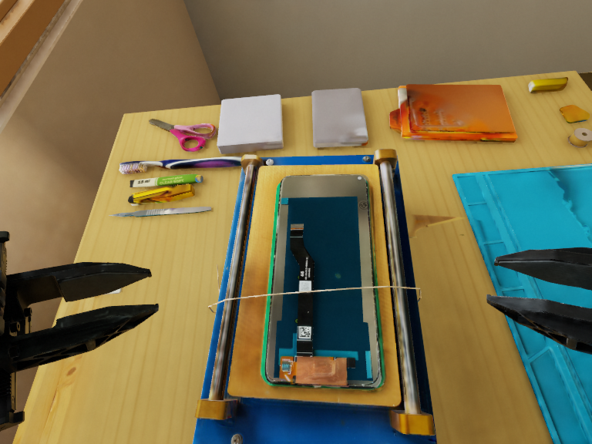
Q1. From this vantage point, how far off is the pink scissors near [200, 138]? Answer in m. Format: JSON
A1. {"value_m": 0.455}

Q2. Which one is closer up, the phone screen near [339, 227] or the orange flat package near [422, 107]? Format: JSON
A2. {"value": "phone screen"}

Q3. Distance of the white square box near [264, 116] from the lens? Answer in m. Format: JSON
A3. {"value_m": 0.449}

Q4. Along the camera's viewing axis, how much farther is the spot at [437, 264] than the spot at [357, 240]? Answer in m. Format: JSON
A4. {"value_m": 0.106}

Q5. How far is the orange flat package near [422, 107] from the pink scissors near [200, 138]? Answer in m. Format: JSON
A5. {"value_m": 0.326}

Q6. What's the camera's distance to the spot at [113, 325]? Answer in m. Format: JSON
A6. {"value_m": 0.184}

